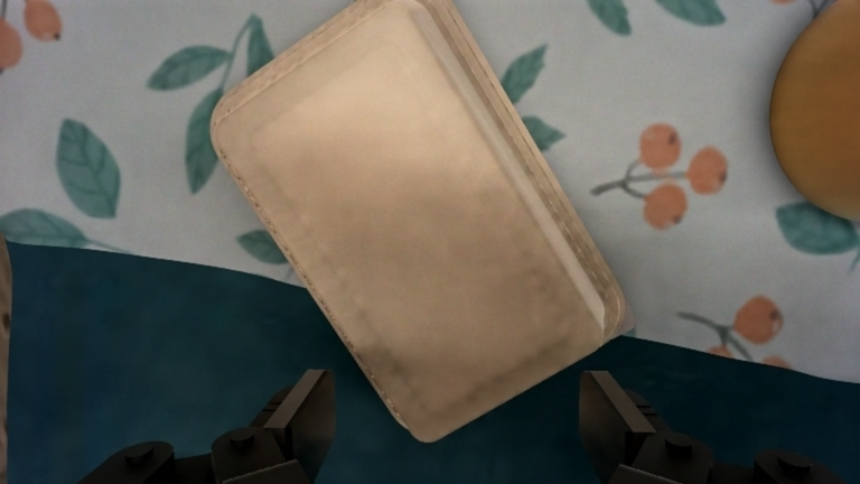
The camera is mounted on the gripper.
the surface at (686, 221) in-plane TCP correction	10 centimeters to the right and 5 centimeters up
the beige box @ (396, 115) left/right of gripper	left
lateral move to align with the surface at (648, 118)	8 centimeters to the right
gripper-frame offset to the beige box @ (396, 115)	2 centimeters to the left, 9 centimeters up and 3 centimeters forward
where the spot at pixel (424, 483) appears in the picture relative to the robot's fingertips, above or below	below
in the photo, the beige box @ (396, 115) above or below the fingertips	above
